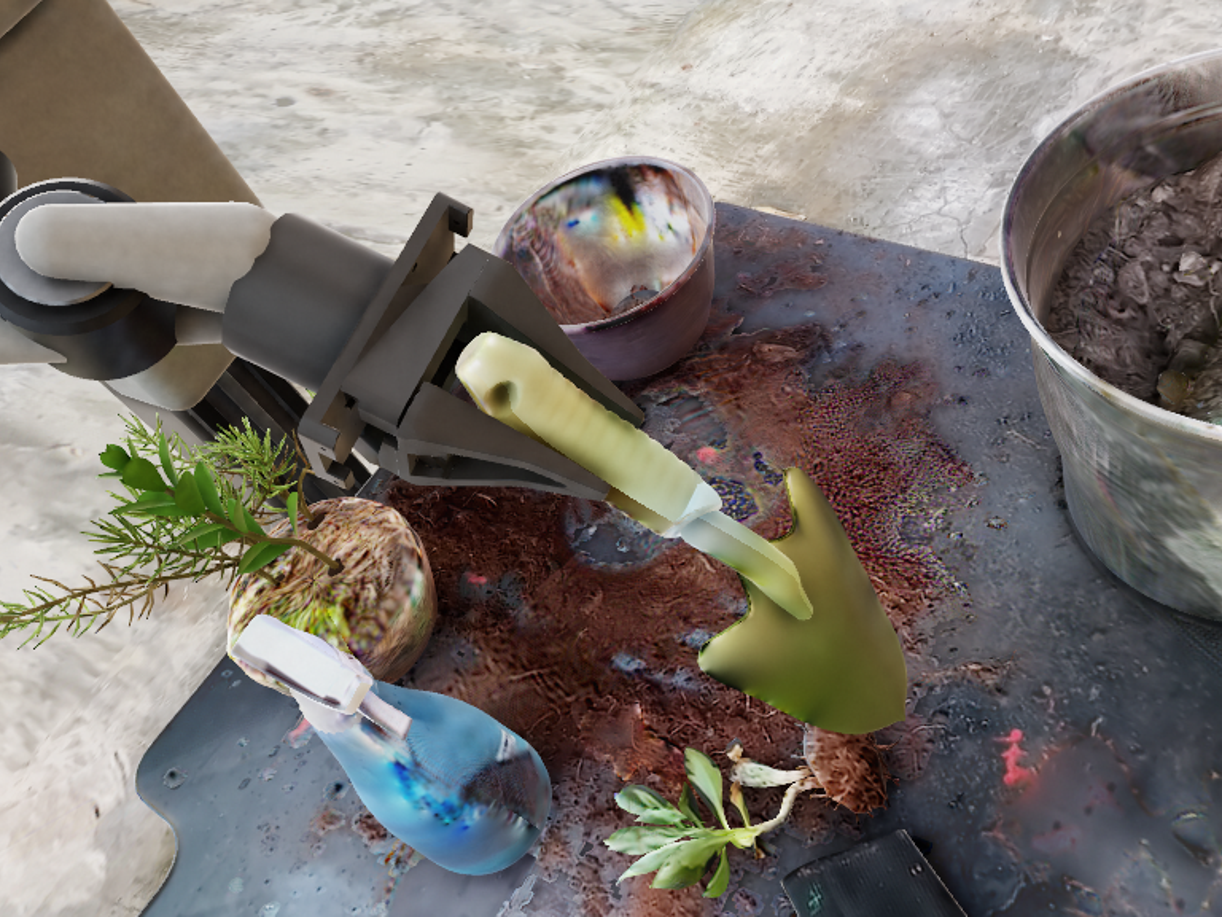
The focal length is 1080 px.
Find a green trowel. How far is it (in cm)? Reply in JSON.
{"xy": [815, 608], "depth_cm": 48.9}
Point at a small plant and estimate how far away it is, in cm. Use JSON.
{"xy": [856, 785], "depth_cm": 57.9}
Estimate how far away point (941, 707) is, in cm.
62.8
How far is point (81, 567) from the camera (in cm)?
196.5
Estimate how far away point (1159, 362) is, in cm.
57.7
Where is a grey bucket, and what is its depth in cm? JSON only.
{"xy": [1151, 234], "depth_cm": 59.3}
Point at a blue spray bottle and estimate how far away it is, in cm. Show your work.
Location: (497, 787)
Endpoints: (390, 832), (475, 708)
Size in pixels = √((475 - 390)² + (832 - 708)²) = 150 px
True size ≈ 7.8 cm
Depth = focal length · true size / size in pixels = 1080 · 7.8 / 150 = 56.2 cm
